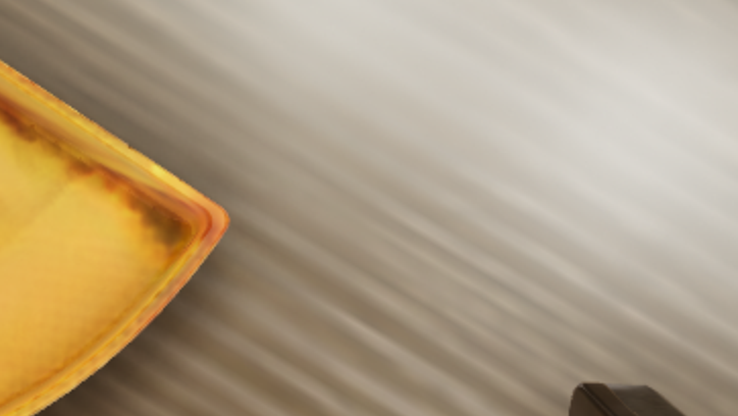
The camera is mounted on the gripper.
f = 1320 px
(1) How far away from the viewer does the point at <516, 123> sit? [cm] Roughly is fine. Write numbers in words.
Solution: Seventeen centimetres
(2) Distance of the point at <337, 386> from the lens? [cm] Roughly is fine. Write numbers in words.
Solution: Sixteen centimetres
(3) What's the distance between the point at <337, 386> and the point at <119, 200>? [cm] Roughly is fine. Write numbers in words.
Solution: Four centimetres
